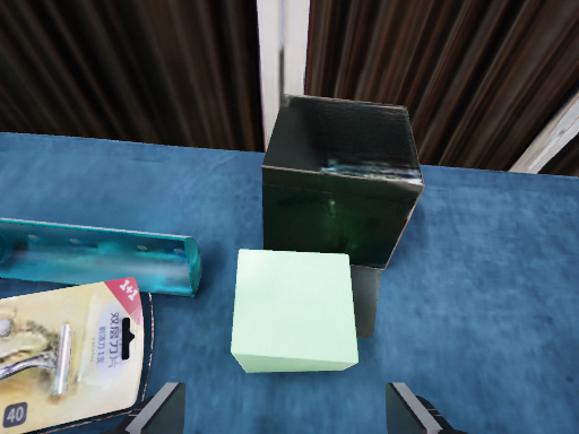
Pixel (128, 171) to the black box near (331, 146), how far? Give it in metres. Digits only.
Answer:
0.222
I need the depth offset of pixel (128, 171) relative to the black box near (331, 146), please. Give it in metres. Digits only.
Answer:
0.101
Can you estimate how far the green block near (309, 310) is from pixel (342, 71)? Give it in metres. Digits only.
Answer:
0.325
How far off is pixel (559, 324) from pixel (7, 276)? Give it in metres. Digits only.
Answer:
0.442
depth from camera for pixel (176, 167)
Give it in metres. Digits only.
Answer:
0.329
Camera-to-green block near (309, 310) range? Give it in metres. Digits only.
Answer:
0.177
